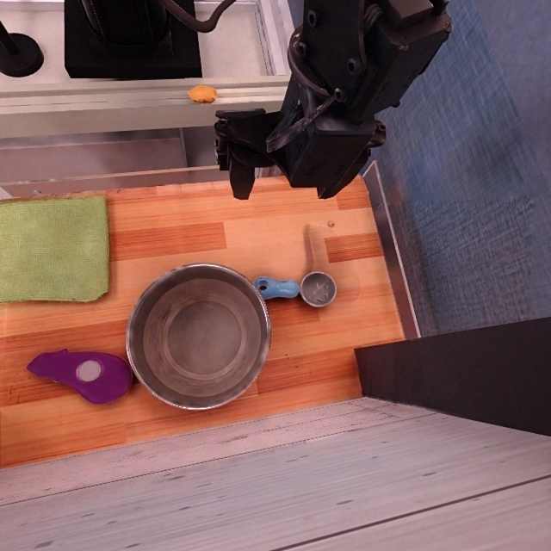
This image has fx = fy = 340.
(1) If I'm looking through this camera, how far away is the purple toy eggplant at 93,371? Use millimetres.
Solution: Roughly 296 millimetres from the viewpoint.
(2) How far away does the blue-handled grey spoon at 314,292 sit from the point where this was shot? Use millimetres.
Solution: Depth: 351 millimetres.
(3) Do you think pixel 98,277 or pixel 192,55 is closer to the camera?
Solution: Pretty sure it's pixel 98,277.
(4) Is pixel 244,361 more remote from the camera than pixel 34,144?
Solution: No
(5) Quick one: depth of the silver metal pot at 180,324? Use millimetres.
Solution: I'd say 325 millimetres.
(6) Checking: how far is the blue-handled grey spoon at 314,292 from the silver metal pot at 180,324? Use millimetres.
Solution: Somewhere around 139 millimetres.
